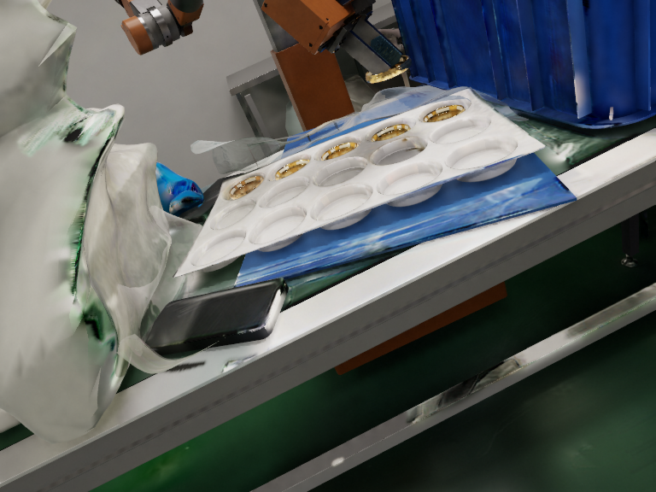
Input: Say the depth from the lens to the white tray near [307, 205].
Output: 59.0 centimetres
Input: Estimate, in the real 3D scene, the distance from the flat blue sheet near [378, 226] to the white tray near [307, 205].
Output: 12.1 centimetres
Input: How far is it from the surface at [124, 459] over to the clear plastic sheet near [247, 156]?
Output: 59.2 centimetres
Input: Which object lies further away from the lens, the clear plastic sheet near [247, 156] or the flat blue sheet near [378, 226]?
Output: the clear plastic sheet
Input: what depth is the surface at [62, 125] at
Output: 43.0 centimetres
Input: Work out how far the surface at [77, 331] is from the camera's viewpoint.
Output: 35.4 centimetres
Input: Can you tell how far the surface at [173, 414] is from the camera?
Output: 41.7 centimetres
